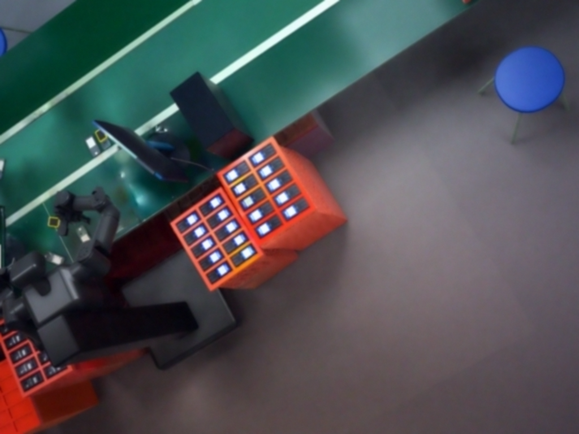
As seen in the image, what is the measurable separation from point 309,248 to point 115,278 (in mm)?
1252

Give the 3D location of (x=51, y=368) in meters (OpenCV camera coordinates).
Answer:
(-1.201, 0.762, 3.510)

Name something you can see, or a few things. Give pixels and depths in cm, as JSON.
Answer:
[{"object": "computer case", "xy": [203, 118], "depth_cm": 317.7}, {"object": "monitor", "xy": [174, 170], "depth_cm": 330.0}]

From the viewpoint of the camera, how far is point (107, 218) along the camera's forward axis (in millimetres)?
3065

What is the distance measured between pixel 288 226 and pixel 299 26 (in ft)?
3.26

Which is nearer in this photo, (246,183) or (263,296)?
(246,183)

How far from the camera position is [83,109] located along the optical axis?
369.2 cm

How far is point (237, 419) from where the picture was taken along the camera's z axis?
413.3 cm

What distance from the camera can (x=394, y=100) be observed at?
4.03m

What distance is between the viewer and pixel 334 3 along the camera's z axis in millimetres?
3375

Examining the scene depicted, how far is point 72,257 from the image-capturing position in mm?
3647

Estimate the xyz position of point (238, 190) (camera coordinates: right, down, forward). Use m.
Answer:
(-0.242, -0.126, 3.329)

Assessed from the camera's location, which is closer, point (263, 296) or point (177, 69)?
point (177, 69)

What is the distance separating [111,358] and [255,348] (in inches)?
32.69

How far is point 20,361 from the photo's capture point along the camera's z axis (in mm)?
3560

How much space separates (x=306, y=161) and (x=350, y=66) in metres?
0.74

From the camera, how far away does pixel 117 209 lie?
10.263ft

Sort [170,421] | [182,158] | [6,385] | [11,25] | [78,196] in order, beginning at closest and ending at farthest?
[78,196] < [182,158] < [6,385] < [170,421] < [11,25]
